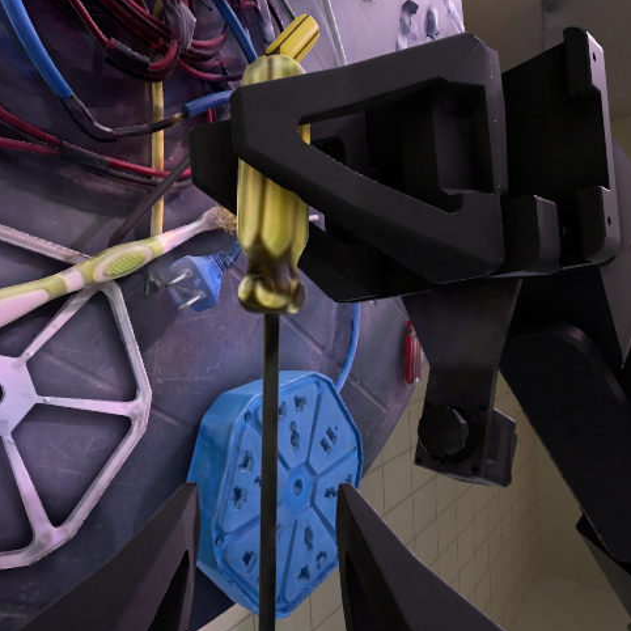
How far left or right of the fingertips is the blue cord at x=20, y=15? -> Left: 8.9 centimetres
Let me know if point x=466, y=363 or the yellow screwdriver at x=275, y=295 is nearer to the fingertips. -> The yellow screwdriver at x=275, y=295
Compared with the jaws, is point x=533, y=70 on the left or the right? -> Right
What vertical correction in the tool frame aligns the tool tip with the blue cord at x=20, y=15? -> Up: 11.9 centimetres
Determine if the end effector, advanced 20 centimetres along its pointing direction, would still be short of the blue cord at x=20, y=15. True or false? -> False
